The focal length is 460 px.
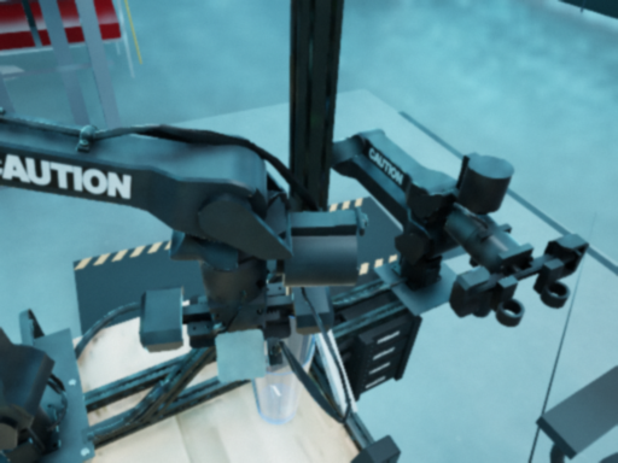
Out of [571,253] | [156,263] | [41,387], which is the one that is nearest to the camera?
[41,387]

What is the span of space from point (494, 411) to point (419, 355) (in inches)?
11.74

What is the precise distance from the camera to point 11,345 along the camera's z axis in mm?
459

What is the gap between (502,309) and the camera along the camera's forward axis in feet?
1.829

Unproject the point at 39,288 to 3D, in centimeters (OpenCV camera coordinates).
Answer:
(-105.8, 22.5, 179.4)

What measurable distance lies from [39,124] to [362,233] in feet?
0.769

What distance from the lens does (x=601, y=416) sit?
76.5cm

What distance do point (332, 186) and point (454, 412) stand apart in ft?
4.303

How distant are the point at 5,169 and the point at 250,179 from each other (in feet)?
0.502

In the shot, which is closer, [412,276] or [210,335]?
[210,335]

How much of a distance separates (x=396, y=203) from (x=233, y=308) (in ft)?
1.431

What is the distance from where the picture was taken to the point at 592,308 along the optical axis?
189.0 centimetres

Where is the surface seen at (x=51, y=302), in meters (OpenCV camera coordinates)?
(-0.985, 0.270, 1.748)

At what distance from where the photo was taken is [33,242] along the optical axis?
1986mm

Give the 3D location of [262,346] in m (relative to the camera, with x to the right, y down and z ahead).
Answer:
(-0.041, 0.102, 0.405)

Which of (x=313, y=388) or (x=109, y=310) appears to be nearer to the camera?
(x=313, y=388)

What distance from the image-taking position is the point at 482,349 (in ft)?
5.580

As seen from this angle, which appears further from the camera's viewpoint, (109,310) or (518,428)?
(109,310)

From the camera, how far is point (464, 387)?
61.96 inches

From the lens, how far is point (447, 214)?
68.0 cm

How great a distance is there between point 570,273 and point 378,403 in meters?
1.040

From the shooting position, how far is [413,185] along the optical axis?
689 mm

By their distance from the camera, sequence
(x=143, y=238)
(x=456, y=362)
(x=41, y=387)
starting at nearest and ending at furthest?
(x=41, y=387), (x=456, y=362), (x=143, y=238)
